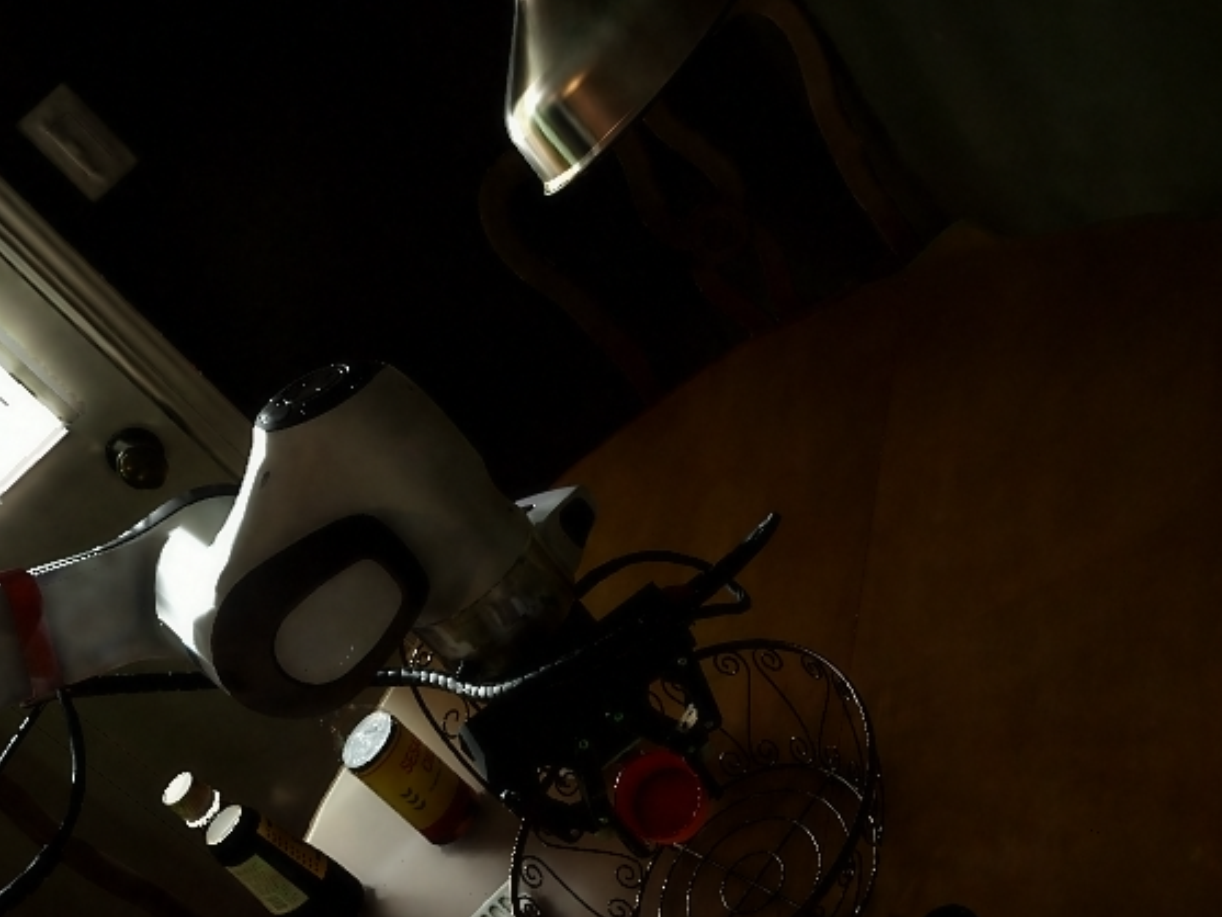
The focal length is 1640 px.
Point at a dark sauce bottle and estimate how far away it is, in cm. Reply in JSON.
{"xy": [330, 904], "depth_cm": 146.8}
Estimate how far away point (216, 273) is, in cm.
201.5
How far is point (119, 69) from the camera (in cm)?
187.6
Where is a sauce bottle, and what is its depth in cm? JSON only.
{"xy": [406, 768], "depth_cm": 143.3}
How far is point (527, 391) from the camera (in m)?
2.265
